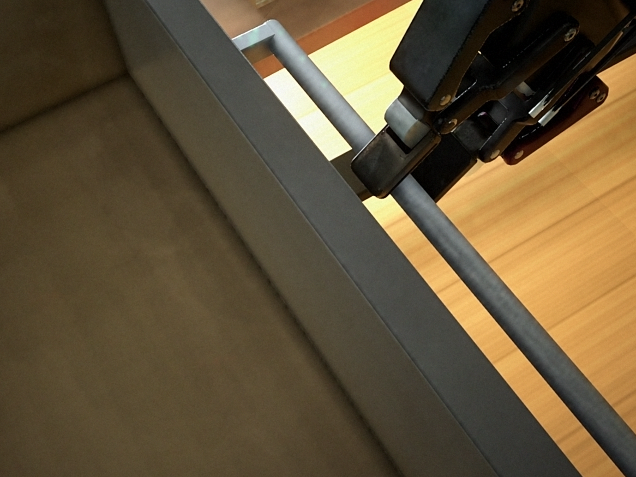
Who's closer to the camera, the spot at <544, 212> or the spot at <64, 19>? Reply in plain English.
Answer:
Between the spot at <64, 19> and the spot at <544, 212>, the nearer to the camera turns out to be the spot at <64, 19>.
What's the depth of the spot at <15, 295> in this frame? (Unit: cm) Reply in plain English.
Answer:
From the viewpoint of this photo, the spot at <15, 295> is 49 cm away.
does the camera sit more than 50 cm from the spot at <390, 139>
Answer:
Nope
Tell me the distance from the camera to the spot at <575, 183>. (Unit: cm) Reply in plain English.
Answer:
In this image, the depth of the spot at <575, 183> is roughly 137 cm.
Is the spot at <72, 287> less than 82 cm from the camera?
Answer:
Yep
